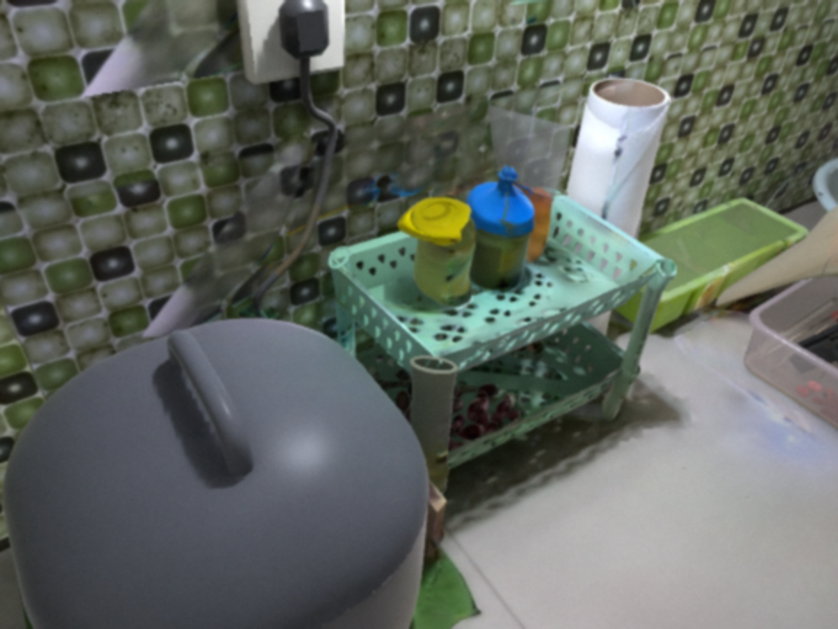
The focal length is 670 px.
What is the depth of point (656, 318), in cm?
85.4
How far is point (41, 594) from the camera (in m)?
0.380
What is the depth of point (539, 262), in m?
0.701
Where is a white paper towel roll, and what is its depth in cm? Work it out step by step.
Pixel: (617, 136)
Endpoints: (576, 145), (652, 163)
Size in pixels = √((652 - 576)² + (163 - 145)²) = 78 px
Actual size ≈ 8.1 cm
Distance = focal length × actual size / size in pixels = 670 × 8.1 / 78 = 69.6 cm
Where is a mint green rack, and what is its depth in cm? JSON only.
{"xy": [370, 307], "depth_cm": 58.4}
